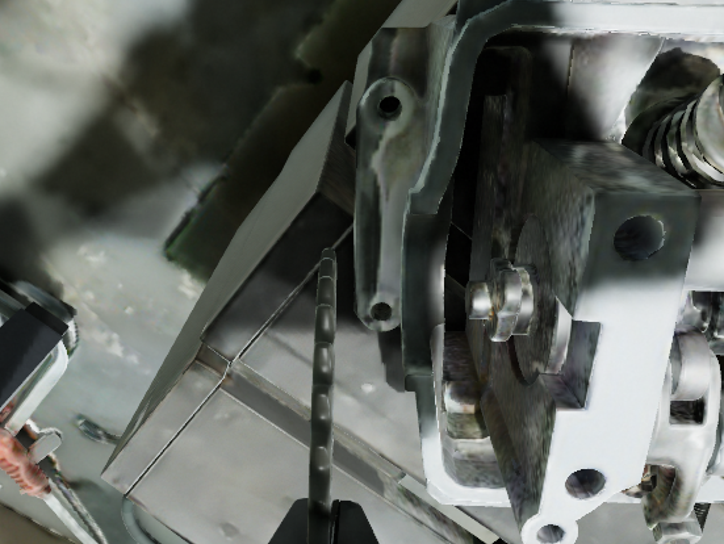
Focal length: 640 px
How long would a straight line from the sprocket located at (319, 380) to pixel (16, 505) be in inches? Reply in plain English.
Answer: In the real scene, the sprocket located at (319, 380) and pixel (16, 505) are separated by 30 inches, point to point.
How far is the sprocket located at (319, 380) from where the picture was taken in inches? Reply in plain English.
Answer: From the viewpoint of this photo, the sprocket located at (319, 380) is 3 inches away.
Find the distance between pixel (16, 505) and the camera. Report lengths in inches. Reply in plain English.
Answer: The distance between the camera and pixel (16, 505) comes out to 28 inches.
Between pixel (339, 375) and pixel (318, 87), which is at greater depth? Reply in plain English.
Answer: Between pixel (339, 375) and pixel (318, 87), the object deeper in the scene is pixel (318, 87).
Estimate the camera's range to pixel (235, 25). Report lengths in inches. Reply in plain English.
Answer: The range from the camera to pixel (235, 25) is 20 inches.
Say which is more distant from the camera: pixel (364, 126) or pixel (129, 364). Reply in plain English.
Answer: As for pixel (364, 126) and pixel (129, 364), the farther away is pixel (129, 364).
Estimate the real-world distance between pixel (235, 25) and pixel (129, 364). Report lengths in inches. Reply in plain English.
Answer: distance from pixel (235, 25) to pixel (129, 364) is roughly 13 inches
